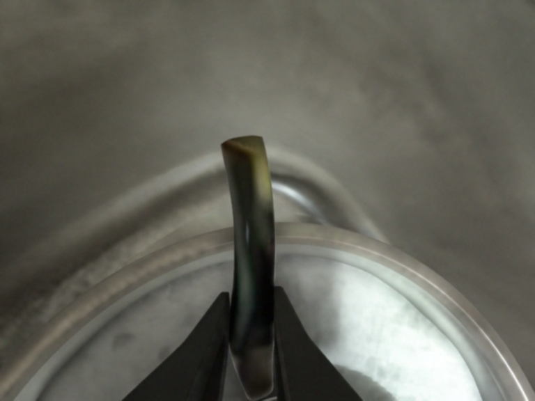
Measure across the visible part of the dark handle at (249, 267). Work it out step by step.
Real size ≈ 1.5 cm
Edge pixels: (233, 268), (275, 267)
Size in pixels = √((275 − 233)² + (268 − 267)²) = 42 px
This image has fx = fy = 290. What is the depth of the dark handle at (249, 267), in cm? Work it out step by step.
Distance = focal length × real size ÷ size in pixels = 290 × 1.5 ÷ 42 = 10.4 cm
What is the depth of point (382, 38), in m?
0.12
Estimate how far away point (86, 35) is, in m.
0.08
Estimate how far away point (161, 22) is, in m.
0.09
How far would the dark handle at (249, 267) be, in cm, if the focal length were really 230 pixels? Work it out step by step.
Distance = focal length × real size ÷ size in pixels = 230 × 1.5 ÷ 42 = 8.2 cm
